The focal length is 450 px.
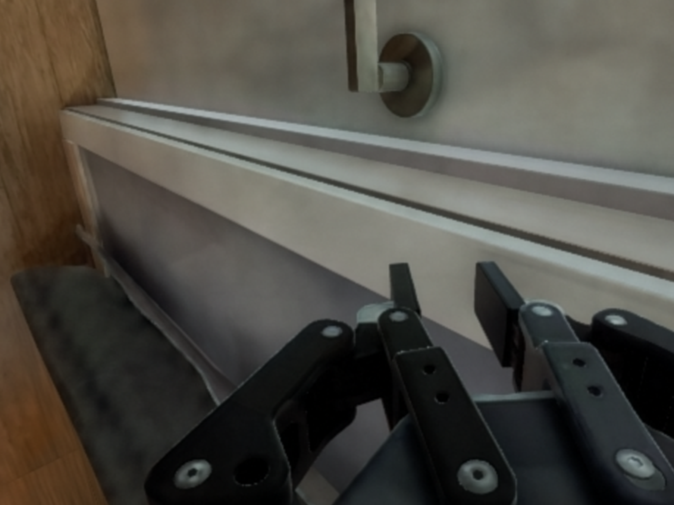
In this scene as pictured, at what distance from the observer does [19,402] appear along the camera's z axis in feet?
3.858

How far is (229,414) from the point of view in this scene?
0.093m

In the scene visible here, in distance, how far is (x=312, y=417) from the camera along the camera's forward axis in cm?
12.3

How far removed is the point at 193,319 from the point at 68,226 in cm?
59.0

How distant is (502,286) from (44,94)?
1.153m

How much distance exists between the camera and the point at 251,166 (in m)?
0.402

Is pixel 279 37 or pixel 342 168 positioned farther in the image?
pixel 279 37

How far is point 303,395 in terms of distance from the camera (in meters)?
0.103

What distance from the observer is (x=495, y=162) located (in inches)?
11.35

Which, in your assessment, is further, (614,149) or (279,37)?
(279,37)

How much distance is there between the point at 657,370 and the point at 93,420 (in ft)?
2.314

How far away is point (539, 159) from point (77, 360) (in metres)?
0.754

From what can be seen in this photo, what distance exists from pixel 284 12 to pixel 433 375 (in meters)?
0.495

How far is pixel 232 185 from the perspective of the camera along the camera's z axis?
428 millimetres

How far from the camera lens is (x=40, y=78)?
1006 millimetres

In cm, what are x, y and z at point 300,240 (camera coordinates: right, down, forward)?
(-2.6, -1.0, 35.3)

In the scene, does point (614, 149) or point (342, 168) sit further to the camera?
point (342, 168)

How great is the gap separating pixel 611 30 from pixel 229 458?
29.0cm

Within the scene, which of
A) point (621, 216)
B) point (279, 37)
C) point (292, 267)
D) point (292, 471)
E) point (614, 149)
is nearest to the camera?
point (292, 471)

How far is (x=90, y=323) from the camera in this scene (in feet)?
2.858

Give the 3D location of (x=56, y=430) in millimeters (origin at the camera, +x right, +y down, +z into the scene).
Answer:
(-693, 445, 1247)

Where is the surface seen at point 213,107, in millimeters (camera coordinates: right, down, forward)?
(-181, -219, 695)

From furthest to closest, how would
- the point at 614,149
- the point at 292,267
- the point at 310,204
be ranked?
the point at 292,267
the point at 310,204
the point at 614,149
